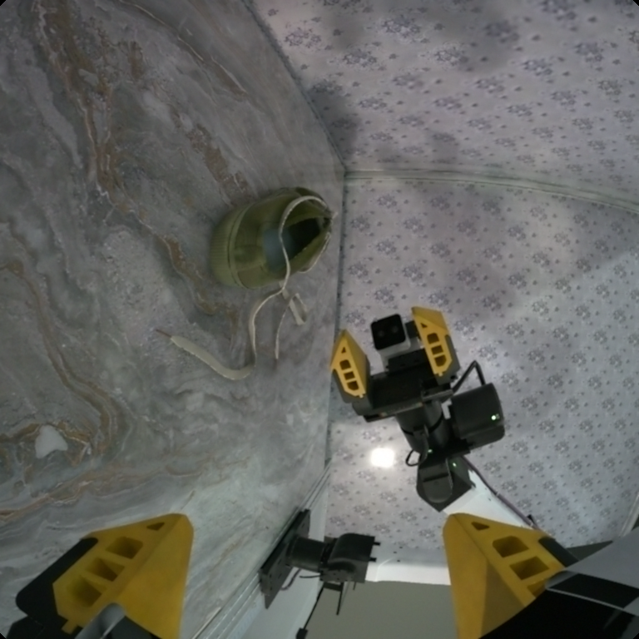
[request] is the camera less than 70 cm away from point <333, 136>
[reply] yep
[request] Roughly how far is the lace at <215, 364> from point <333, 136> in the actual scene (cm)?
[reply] 52.6
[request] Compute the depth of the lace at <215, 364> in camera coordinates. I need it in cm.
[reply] 26.0
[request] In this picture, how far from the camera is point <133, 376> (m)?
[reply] 0.174
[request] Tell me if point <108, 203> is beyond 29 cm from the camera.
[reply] nope
